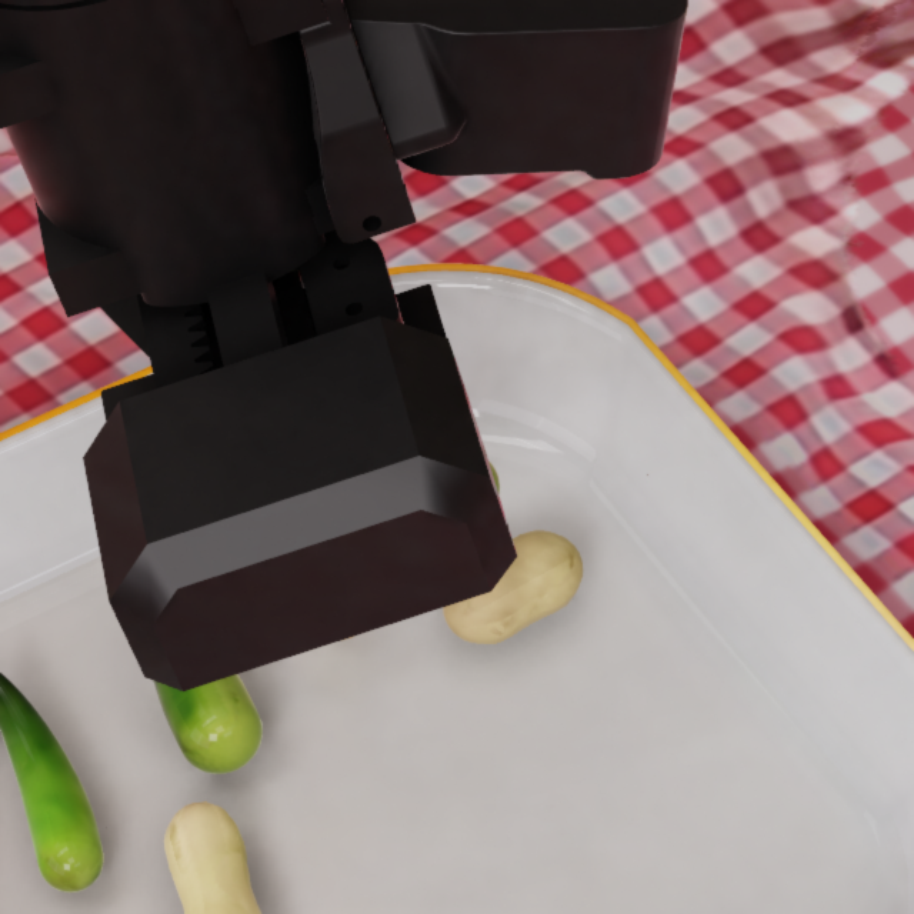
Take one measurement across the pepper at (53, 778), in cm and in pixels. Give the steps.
Real size ≈ 1.1 cm
Edge pixels: (19, 788), (75, 772)
Apparent size = √((75 − 19)² + (788 − 772)²) = 58 px
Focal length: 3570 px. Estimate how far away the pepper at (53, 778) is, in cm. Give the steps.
Depth = focal length × real size ÷ apparent size = 3570 × 1.1 ÷ 58 = 67.7 cm
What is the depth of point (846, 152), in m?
0.807
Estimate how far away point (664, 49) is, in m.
0.581
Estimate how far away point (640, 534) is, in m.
0.725
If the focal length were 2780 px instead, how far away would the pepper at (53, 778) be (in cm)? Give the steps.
Depth = focal length × real size ÷ apparent size = 2780 × 1.1 ÷ 58 = 52.7 cm
